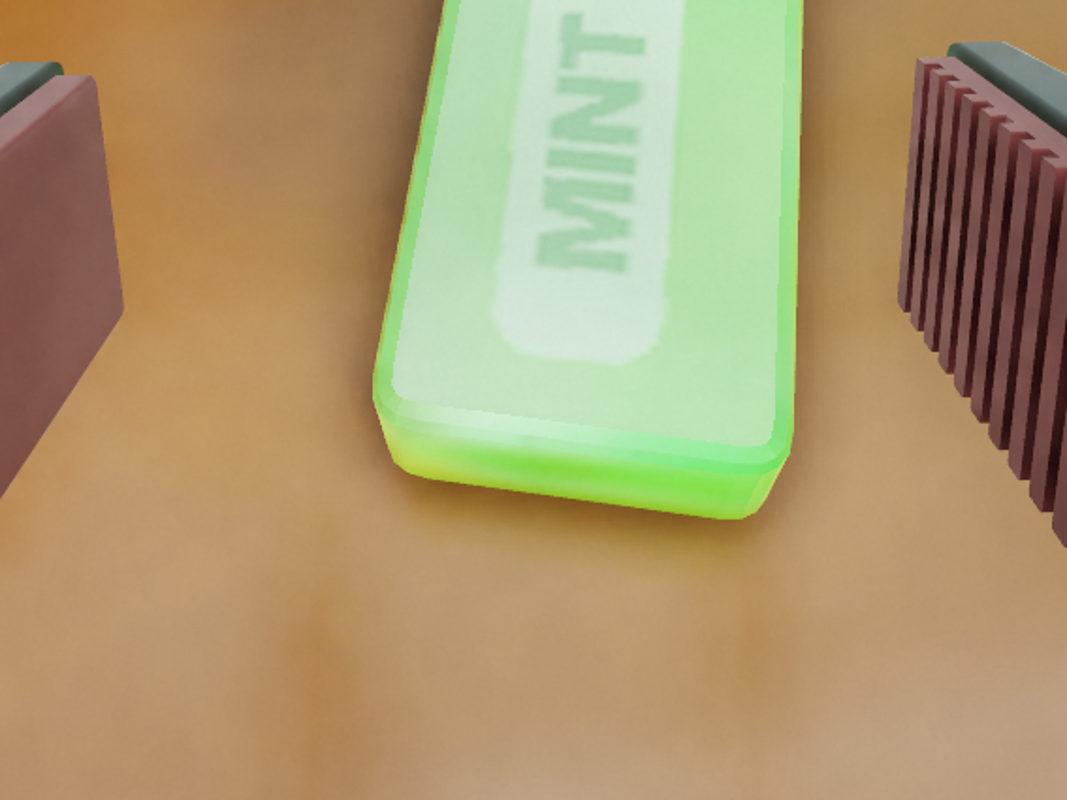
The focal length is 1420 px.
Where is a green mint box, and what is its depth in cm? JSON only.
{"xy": [640, 172], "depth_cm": 17.0}
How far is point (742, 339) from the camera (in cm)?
16.0
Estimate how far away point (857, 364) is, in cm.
18.3
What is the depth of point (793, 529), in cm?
17.4
